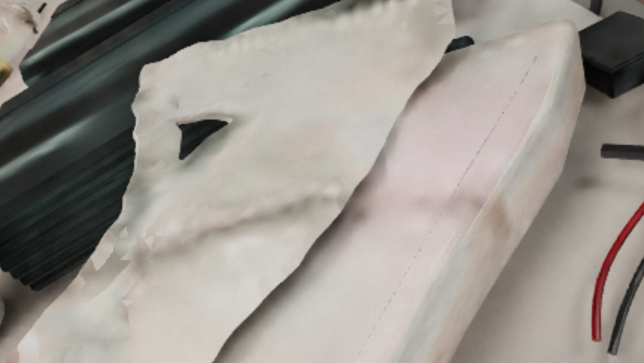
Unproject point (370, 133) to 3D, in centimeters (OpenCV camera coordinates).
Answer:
(1.6, -1.5, 16.7)

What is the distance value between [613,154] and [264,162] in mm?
112

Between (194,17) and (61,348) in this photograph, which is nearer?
(61,348)

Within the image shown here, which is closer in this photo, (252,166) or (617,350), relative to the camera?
(617,350)

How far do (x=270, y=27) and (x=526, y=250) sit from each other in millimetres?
134

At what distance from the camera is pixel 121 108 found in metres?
0.254

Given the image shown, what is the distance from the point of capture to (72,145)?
0.255 metres

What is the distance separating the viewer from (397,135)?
0.558 feet

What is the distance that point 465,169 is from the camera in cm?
14.5

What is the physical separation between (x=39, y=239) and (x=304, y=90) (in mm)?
163

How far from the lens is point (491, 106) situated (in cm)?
15.9

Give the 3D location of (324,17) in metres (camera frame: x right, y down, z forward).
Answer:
(0.001, -0.064, 0.212)

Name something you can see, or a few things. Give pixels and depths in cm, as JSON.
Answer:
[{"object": "off-white crumpled sheet", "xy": [122, 360], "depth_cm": 13.6}]

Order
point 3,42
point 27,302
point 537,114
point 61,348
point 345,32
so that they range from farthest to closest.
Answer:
point 3,42, point 27,302, point 345,32, point 537,114, point 61,348

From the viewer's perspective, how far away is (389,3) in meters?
0.194

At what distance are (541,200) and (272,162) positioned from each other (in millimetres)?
87

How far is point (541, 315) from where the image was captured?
153mm

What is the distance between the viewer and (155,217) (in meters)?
0.159
